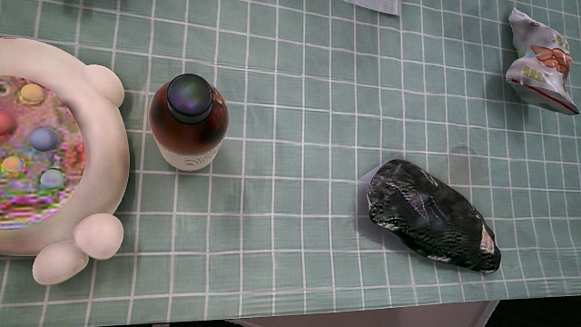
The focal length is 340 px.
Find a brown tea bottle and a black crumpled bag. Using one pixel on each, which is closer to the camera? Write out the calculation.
Brown tea bottle: pixel (198, 151), depth: about 27.4 cm
Black crumpled bag: pixel (414, 217), depth: about 44.8 cm
Depths: 27.4 < 44.8
Closer: brown tea bottle
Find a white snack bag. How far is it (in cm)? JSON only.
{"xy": [538, 50], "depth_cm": 53.1}
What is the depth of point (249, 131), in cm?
43.3
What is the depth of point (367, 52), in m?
0.499
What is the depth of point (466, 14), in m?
0.564
